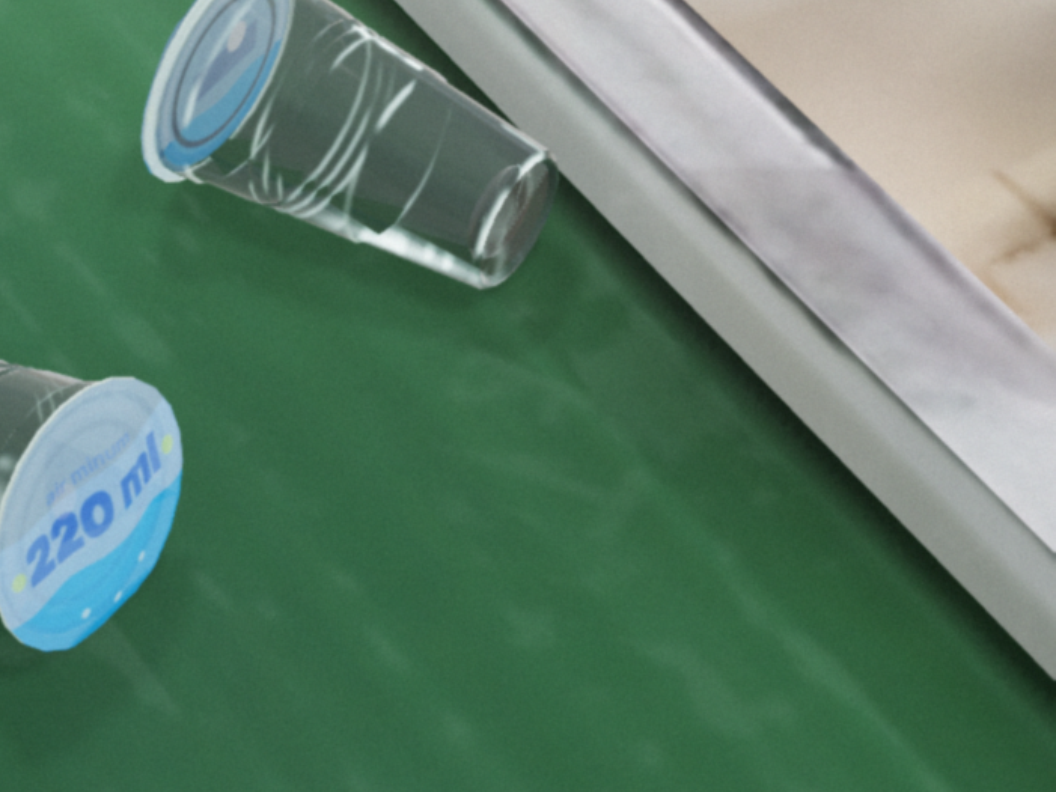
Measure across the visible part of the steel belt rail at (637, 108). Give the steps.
Real span: about 5.2 cm
Edge pixels: (566, 177), (717, 31)
Apparent span = sqrt((717 - 566)^2 + (177 - 31)^2) = 210 px
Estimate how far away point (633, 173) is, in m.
1.013
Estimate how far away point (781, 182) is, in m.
0.989
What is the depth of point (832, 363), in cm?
95.8
